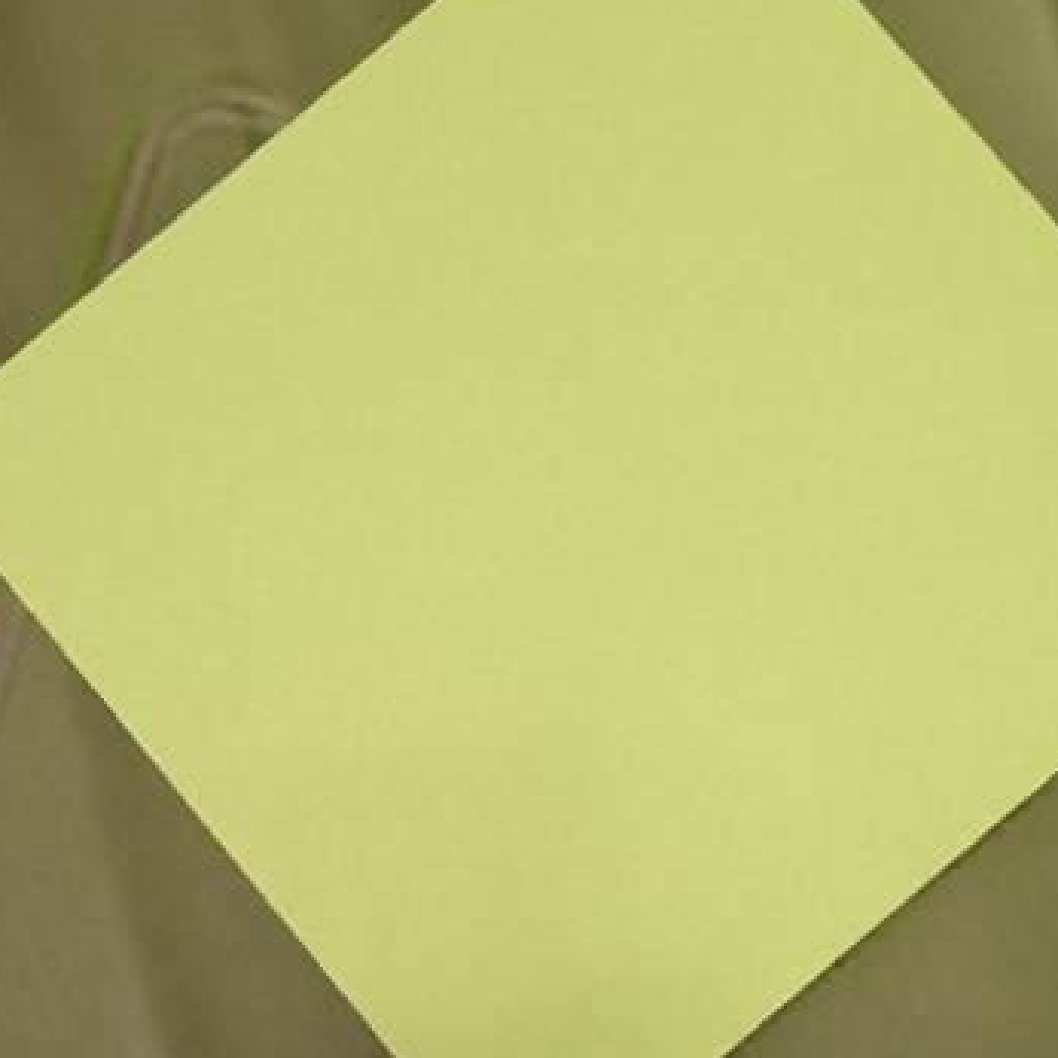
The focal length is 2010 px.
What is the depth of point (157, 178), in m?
0.155
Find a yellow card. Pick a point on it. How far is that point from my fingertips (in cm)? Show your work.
Where the fingertips would meet: pixel (815, 920), depth ≈ 7.9 cm
Yellow card: pixel (425, 407), depth ≈ 15.1 cm
Forward = object depth - fingertip depth = 15.1 - 7.9 = 7.2 cm
Right of the fingertips ≈ -2.5 cm
Down from the fingertips ≈ -2.9 cm
Total distance = √(forward² + right² + down²) = √(7.2² + (-2.5)² + (-2.9)²) = 8.2 cm
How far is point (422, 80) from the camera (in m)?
0.153
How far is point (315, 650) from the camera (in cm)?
15.0
